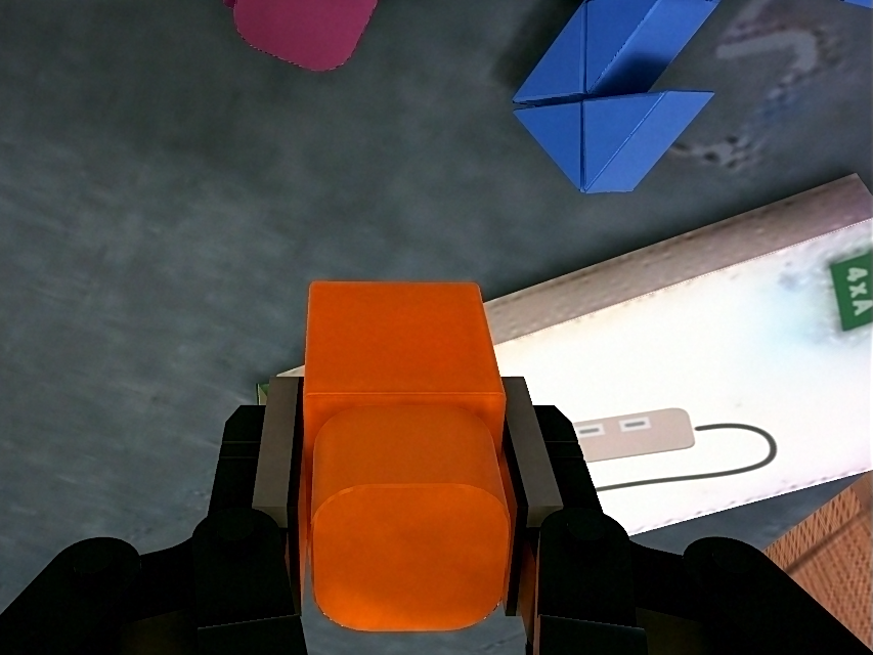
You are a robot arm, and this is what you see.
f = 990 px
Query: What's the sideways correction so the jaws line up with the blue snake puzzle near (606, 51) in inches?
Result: 2.1 inches to the right
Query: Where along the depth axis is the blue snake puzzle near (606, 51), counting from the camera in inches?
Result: ~9.3 inches
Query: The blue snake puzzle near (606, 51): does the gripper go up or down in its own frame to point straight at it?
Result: up
